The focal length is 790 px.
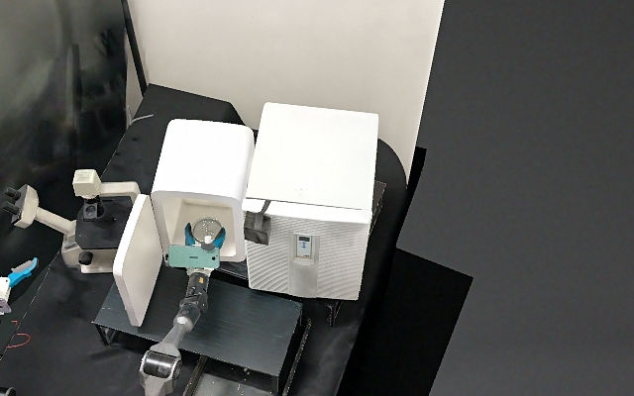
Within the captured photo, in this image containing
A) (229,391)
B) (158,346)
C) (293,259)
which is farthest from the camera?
(229,391)

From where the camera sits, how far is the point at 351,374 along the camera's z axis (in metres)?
3.24

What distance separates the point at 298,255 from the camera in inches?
87.42

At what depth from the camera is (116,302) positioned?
7.979 feet

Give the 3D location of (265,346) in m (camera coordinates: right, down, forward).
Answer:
(-0.153, 0.443, 2.356)

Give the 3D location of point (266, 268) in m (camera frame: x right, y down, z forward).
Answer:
(-0.146, 0.207, 2.300)

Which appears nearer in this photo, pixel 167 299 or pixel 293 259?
pixel 293 259

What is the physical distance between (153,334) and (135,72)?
1.19 metres

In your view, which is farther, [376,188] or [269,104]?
[376,188]

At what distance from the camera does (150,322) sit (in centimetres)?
239.6

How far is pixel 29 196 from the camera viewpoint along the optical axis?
8.097ft

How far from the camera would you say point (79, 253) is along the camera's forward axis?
261.4 centimetres

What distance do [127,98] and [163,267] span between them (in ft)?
3.40

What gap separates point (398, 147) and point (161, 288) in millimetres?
1033

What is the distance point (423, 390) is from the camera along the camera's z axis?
321.0 centimetres

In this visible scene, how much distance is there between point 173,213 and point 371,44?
2.854 ft

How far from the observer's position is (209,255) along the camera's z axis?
2.31 meters
